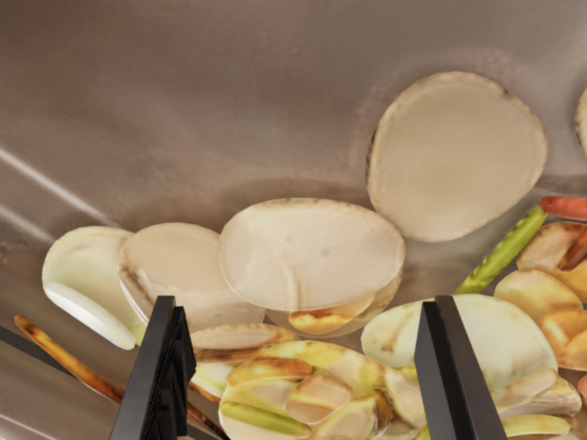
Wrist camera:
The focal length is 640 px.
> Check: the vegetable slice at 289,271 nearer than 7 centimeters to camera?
No.
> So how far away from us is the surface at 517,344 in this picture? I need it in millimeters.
~172 millimeters.
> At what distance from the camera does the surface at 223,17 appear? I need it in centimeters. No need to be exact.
~14 centimeters.
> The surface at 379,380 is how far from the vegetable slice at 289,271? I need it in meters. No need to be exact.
~0.04 meters.
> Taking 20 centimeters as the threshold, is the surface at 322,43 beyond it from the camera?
No.
